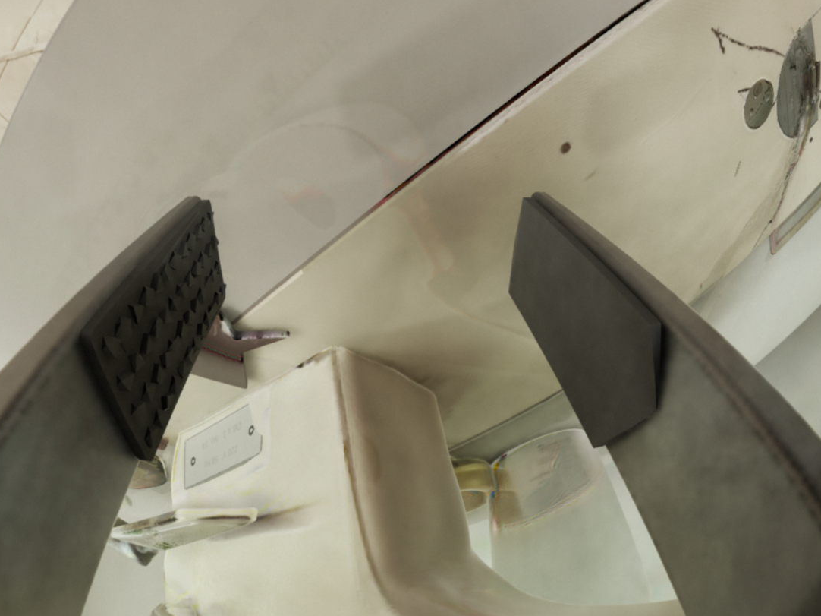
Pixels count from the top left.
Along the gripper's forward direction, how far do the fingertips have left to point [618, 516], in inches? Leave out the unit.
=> 1.0
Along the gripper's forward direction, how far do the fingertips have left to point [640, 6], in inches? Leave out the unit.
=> 1.5
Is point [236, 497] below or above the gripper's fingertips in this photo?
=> below
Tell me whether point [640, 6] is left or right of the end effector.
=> right
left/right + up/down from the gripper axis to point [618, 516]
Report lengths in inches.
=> right by 7.0, down by 8.8
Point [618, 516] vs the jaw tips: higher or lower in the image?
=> lower
